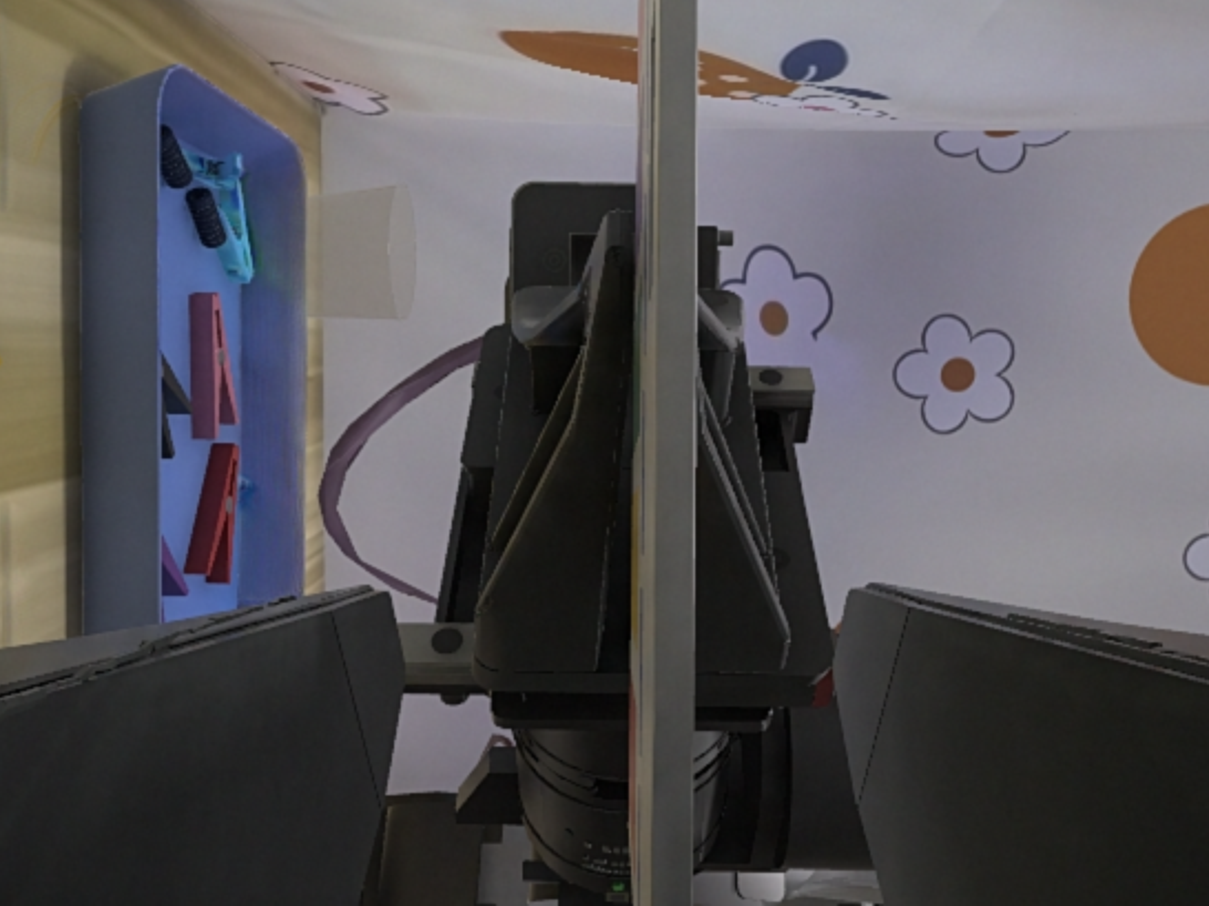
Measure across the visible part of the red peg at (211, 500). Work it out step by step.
Real span ≈ 7.1 cm
Edge pixels: (206, 582), (216, 443)
Span in the image = sqrt((216 - 206)^2 + (582 - 443)^2) = 139 px
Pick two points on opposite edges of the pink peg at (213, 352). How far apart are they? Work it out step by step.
Real span ≈ 7.1 cm
Edge pixels: (212, 292), (215, 438)
Span in the image = sqrt((215 - 212)^2 + (438 - 292)^2) = 146 px
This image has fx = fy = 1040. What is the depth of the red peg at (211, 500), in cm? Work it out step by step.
Depth = focal length * real span / span in the image = 1040 * 7.1 / 139 = 53.1 cm
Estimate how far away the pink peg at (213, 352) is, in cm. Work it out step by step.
Depth = focal length * real span / span in the image = 1040 * 7.1 / 146 = 50.6 cm
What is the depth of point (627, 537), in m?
0.198
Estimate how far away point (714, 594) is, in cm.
16.0
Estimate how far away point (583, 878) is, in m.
0.270
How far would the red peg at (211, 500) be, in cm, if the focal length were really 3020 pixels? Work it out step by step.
Depth = focal length * real span / span in the image = 3020 * 7.1 / 139 = 154.3 cm
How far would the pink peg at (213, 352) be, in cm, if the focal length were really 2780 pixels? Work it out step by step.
Depth = focal length * real span / span in the image = 2780 * 7.1 / 146 = 135.2 cm
